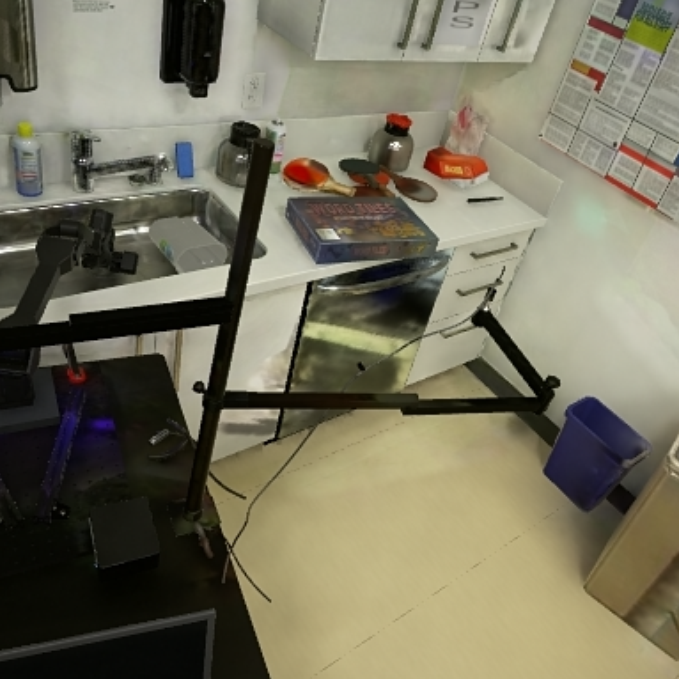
Checking: how far is the translucent plastic container near (167, 233) from the red paddle near (304, 169), in m?
=> roughly 0.54 meters
Is the surface at (502, 149) further back in the scene than the surface at (396, 240)? (Y/N)
=> Y
Find which of the surface at (662, 589) and the surface at (476, 169) lies farther from the camera.
=> the surface at (476, 169)
Now find how far the surface at (476, 169) is from the surface at (502, 149). In m, please.
=> roughly 0.20 meters
